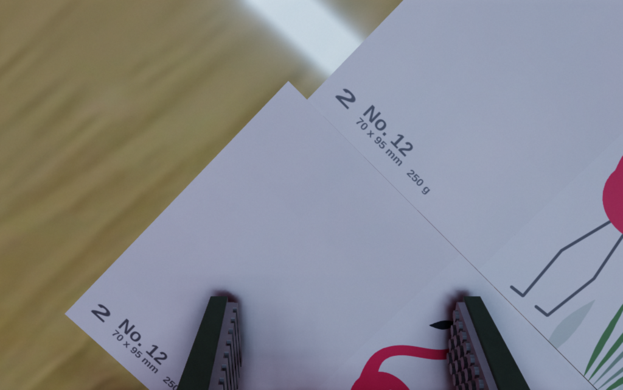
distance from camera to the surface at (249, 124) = 15.6 centimetres
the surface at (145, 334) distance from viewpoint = 16.6 centimetres
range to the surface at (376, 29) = 15.3 centimetres
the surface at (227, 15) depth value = 15.3 centimetres
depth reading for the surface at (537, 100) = 15.5 centimetres
